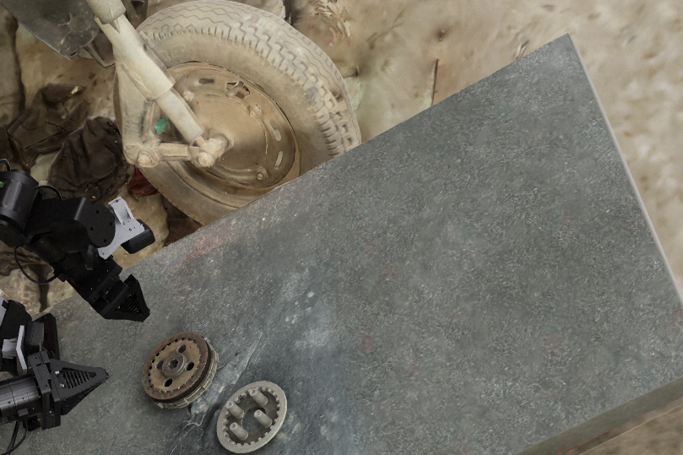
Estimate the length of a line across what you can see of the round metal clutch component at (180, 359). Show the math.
Real span ≈ 11.0 cm
Edges: (147, 393), (202, 338)
Span in the image = √((202 - 147)² + (393 - 338)²) = 78 px
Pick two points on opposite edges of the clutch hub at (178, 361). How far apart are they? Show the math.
Real span ≈ 8.6 cm
Edges: (154, 387), (197, 343)
Span in the image = √((197 - 154)² + (387 - 343)²) = 62 px
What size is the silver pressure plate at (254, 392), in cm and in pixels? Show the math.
Real span ≈ 11.0 cm
Edges: (222, 446), (280, 388)
Span in the image = √((280 - 222)² + (446 - 388)²) = 82 px
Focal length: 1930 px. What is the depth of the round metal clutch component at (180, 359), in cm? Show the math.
Distance = focal length · real span / span in the image = 1930 · 11.0 / 78 = 272.2 cm
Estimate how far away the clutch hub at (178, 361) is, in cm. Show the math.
Distance = focal length · real span / span in the image = 1930 · 8.6 / 62 = 267.7 cm
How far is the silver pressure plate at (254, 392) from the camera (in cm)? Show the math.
Distance = focal length · real span / span in the image = 1930 · 11.0 / 82 = 258.9 cm
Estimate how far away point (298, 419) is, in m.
2.586
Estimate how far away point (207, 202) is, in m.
3.198
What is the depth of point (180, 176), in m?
3.196
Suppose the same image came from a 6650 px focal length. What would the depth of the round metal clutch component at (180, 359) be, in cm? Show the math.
Distance = focal length · real span / span in the image = 6650 · 11.0 / 78 = 937.8 cm
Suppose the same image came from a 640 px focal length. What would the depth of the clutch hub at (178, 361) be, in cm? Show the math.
Distance = focal length · real span / span in the image = 640 · 8.6 / 62 = 88.8 cm
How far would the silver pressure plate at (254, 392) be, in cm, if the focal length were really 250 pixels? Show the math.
Distance = focal length · real span / span in the image = 250 · 11.0 / 82 = 33.5 cm
